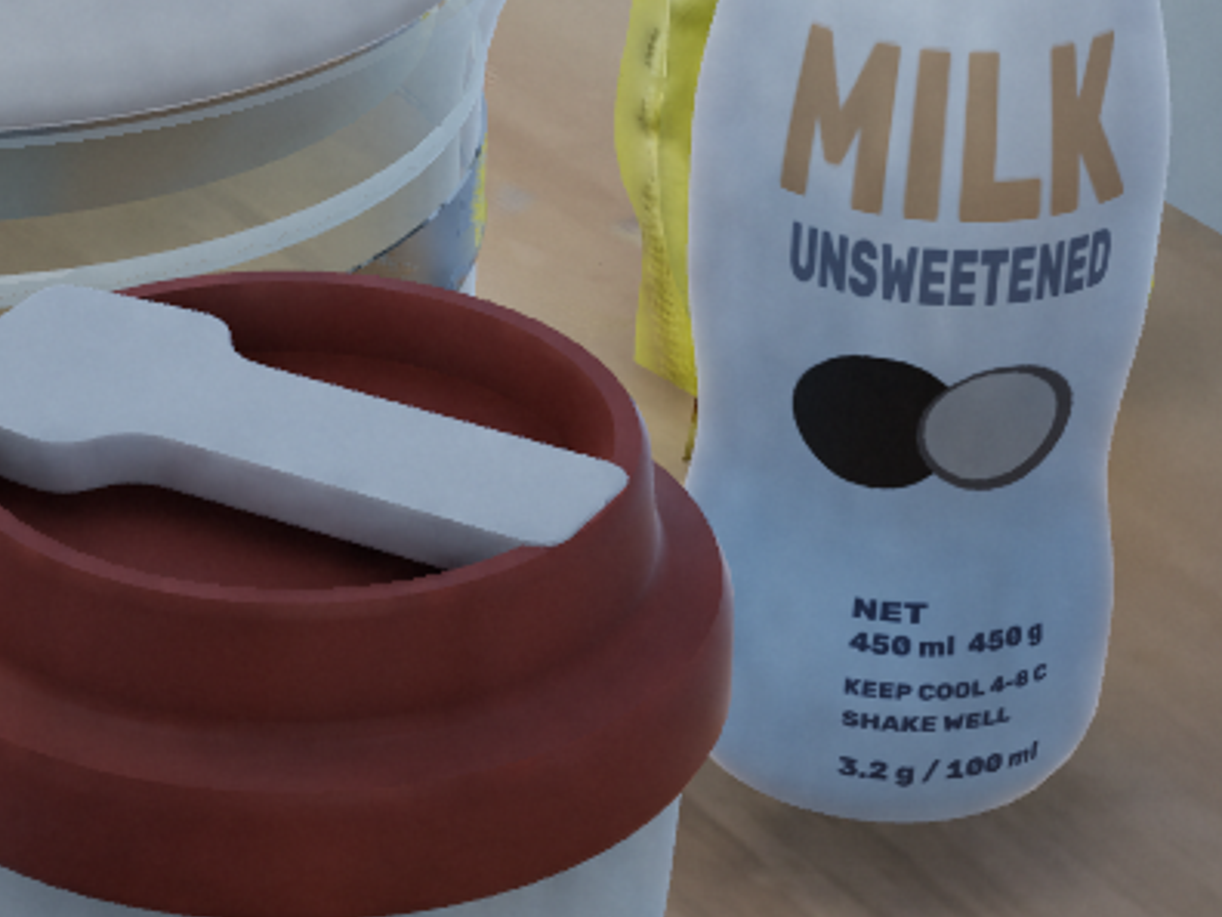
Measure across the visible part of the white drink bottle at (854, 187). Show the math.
Physical span ≈ 6.7 cm
Opposite edges: (688, 186), (1163, 191)
Apparent span = √((1163 - 688)² + (191 - 186)²) = 475 px
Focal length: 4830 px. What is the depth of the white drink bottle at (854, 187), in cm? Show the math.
Depth = focal length · physical span / apparent span = 4830 · 6.7 / 475 = 68.1 cm
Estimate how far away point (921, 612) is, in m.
0.691
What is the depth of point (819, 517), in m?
0.689
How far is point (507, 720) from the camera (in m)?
0.439
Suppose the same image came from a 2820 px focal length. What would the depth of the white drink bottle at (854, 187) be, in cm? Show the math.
Depth = focal length · physical span / apparent span = 2820 · 6.7 / 475 = 39.8 cm
